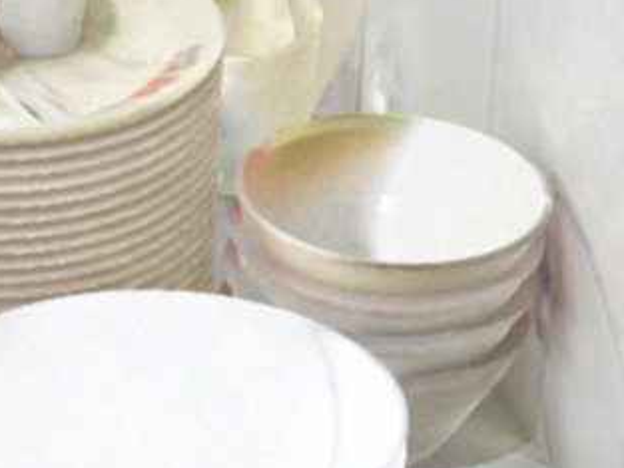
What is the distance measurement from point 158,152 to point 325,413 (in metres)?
0.133

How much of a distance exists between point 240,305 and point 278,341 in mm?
22

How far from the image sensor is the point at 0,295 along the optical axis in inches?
68.89

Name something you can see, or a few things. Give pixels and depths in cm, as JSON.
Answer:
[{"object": "small white cups", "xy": [48, 6], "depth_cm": 181.7}, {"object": "white dishes", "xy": [306, 449], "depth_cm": 173.0}]

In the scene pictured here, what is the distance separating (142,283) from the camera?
1783 millimetres

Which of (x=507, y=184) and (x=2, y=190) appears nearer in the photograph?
(x=2, y=190)

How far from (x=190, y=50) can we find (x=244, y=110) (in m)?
0.257

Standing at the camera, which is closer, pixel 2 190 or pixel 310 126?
pixel 2 190

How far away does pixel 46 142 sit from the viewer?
1.727m

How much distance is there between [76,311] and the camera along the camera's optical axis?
1.748 m

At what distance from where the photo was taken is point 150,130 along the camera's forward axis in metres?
1.755

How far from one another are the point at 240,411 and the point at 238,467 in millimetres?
24

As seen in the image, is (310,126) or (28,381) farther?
(310,126)

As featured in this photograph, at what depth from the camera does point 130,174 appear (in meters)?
1.752

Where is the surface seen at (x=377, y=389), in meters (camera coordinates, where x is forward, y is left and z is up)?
(1.705, -0.027, -0.064)

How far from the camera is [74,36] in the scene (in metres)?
1.836

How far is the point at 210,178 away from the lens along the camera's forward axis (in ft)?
5.954

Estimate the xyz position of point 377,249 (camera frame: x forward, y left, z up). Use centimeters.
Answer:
(185.5, -2.9, -0.7)
